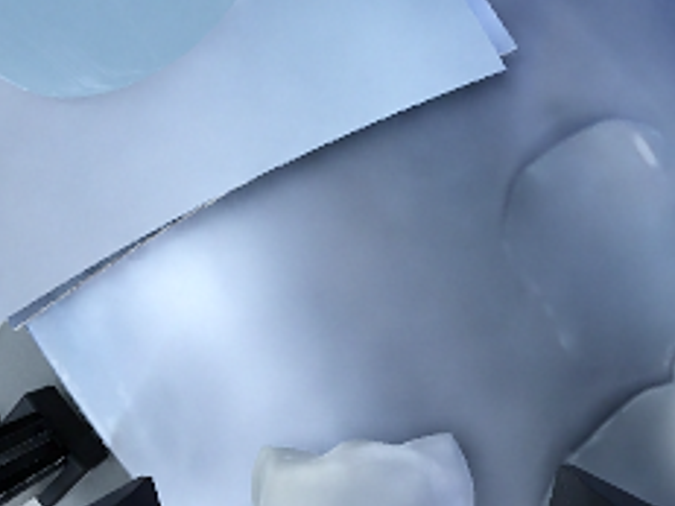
**Question:** How far from the camera would you say point (448, 454) is?
(1) 0.36 m
(2) 0.09 m
(3) 0.05 m
(4) 0.18 m
**Answer:** 4

**Question:** Camera distance of point (653, 19)?
(1) 0.12 m
(2) 0.62 m
(3) 0.36 m
(4) 0.20 m
**Answer:** 4

**Question:** Compute the depth of point (492, 425) in camera coordinates.
(1) 0.20 m
(2) 0.14 m
**Answer:** 1

**Question:** Please tell me the depth of point (106, 264) as seen from the camera.
(1) 0.55 m
(2) 0.34 m
(3) 0.21 m
(4) 0.13 m
**Answer:** 3

**Question:** How much distance separates the camera from point (401, 39)?
(1) 0.20 m
(2) 0.10 m
**Answer:** 1

